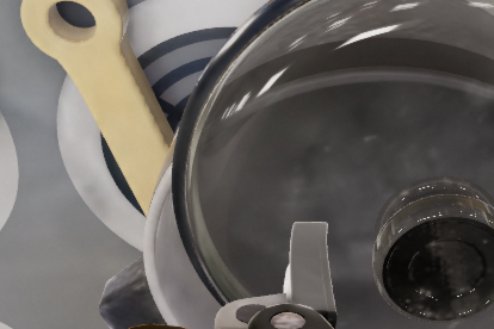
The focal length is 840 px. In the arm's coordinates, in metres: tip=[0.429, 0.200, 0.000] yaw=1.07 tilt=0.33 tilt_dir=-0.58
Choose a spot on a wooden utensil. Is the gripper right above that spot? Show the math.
Wooden utensil: pixel (125, 109)
Spot straight below the gripper: (462, 252)
Gap right in the picture ≈ -0.090 m
Gap up in the picture ≈ -0.021 m, ignoring height (the point only appears above the landing spot because of the viewpoint)
Picture right, in the arm's axes = (cos(yaw), sin(yaw)) = (cos(1.07), sin(1.07)) = (0.480, 0.877)
Picture up, in the arm's axes = (-sin(yaw), cos(yaw)) = (-0.877, 0.480)
Move = gap right × picture right + gap up × picture up = -0.090 × (0.480, 0.877) + (-0.021) × (-0.877, 0.480) = (-0.025, -0.089) m
Target = tip + move = (0.429, 0.200) + (-0.025, -0.089) = (0.404, 0.111) m
Length of the move = √((-0.025)² + (-0.089)²) = 0.092 m
Lined up (within 0.02 m)? 0.092 ≥ 0.02, so no
